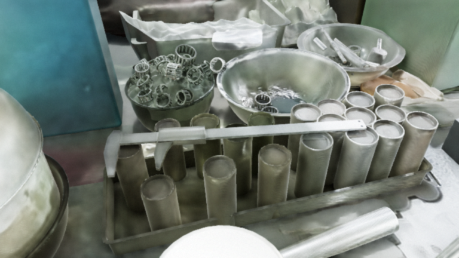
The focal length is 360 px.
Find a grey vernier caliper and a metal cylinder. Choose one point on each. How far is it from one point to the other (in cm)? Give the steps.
Grey vernier caliper: at (170, 135), depth ≈ 42.4 cm
Metal cylinder: at (215, 171), depth ≈ 39.1 cm
Gap in the image plane ≈ 6.6 cm
Depth gap = 42.4 - 39.1 = 3.3 cm
Total distance = √(gap in the image plane² + depth gap²) = √(6.6² + 3.3²) = 7.4 cm
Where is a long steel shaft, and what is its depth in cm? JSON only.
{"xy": [337, 239], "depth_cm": 40.1}
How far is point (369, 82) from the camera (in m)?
0.676
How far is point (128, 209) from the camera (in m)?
0.471
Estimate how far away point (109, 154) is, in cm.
40.3
